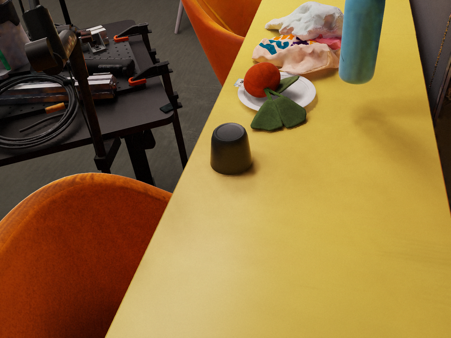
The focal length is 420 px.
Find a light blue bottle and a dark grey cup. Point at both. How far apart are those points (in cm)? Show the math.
Light blue bottle: at (365, 21), depth: about 74.6 cm
Dark grey cup: at (225, 149), depth: about 74.1 cm
Difference in the image plane: about 33.4 cm
Depth difference = 74.6 - 74.1 = 0.5 cm
Straight-line distance = sqrt(difference in the image plane^2 + depth difference^2) = sqrt(33.4^2 + 0.5^2) = 33.4 cm
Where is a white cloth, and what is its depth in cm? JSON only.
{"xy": [330, 20], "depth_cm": 101.3}
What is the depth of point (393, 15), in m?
1.245
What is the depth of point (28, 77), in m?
0.962
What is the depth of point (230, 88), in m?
1.001
